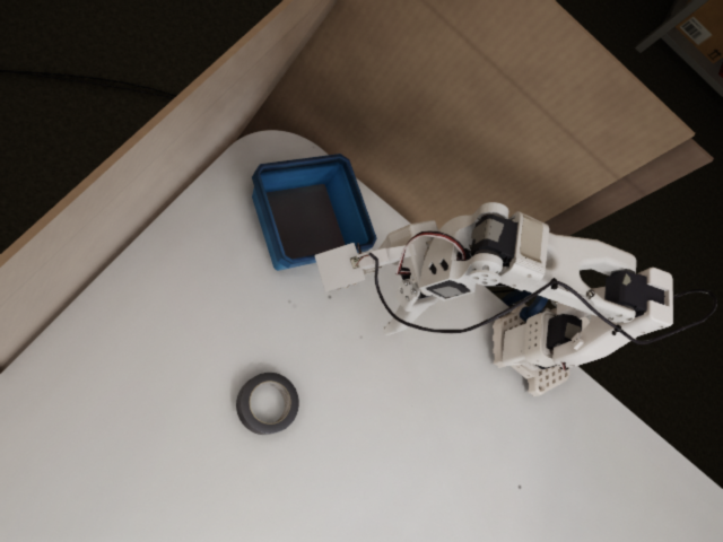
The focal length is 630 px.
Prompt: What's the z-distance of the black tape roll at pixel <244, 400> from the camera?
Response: About 24.0 in.

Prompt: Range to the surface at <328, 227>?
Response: The depth is 28.5 in.

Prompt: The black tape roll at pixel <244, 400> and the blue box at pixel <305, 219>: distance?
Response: Close to 8.5 in.

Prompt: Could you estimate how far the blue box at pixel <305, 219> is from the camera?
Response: The camera is 28.2 in from the blue box at pixel <305, 219>.

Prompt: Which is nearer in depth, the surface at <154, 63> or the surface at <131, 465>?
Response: Going with the surface at <131, 465>.

